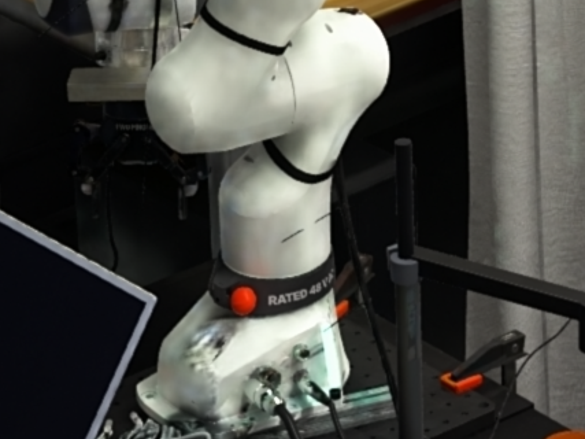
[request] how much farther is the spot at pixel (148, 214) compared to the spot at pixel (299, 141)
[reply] 1.52 m
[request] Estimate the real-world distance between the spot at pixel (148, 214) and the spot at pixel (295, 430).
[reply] 1.56 m
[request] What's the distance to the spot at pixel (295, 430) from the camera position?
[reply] 4.09 m
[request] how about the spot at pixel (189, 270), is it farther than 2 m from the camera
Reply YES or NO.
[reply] YES
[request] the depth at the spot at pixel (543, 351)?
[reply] 4.84 m
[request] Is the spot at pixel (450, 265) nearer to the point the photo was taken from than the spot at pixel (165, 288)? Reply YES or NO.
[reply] YES
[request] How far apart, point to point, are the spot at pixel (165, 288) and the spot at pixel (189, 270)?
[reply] 0.05 m
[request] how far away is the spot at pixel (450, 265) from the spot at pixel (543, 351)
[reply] 1.03 m
